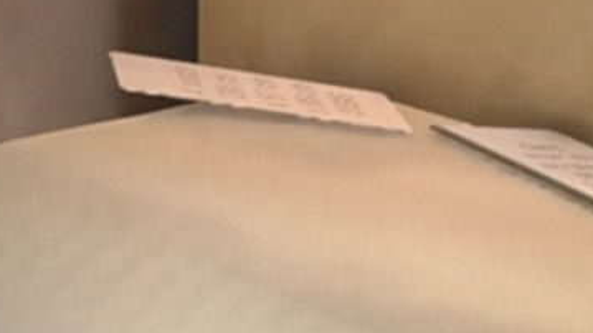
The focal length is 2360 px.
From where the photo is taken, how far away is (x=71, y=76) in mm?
888

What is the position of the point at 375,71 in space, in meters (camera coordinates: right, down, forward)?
(0.028, -0.034, 0.835)

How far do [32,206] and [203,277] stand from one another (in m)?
0.06

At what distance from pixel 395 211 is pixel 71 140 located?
0.10 m

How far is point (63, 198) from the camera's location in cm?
65.9

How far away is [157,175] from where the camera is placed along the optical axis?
0.67 m

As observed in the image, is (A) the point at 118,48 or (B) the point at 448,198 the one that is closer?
(B) the point at 448,198

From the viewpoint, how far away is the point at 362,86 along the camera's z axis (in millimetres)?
840

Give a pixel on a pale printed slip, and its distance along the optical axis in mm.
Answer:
(379, 104), 788 mm

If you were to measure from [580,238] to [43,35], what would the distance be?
10.55 inches

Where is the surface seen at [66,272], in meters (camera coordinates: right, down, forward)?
(-0.062, 0.029, 0.643)

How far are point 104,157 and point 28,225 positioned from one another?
0.04 m

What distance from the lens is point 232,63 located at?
34.20 inches

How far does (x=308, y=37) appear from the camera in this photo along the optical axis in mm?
844

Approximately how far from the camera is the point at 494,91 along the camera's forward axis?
81.1 cm

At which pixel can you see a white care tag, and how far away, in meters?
(583, 168), 0.747 meters

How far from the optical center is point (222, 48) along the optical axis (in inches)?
34.21
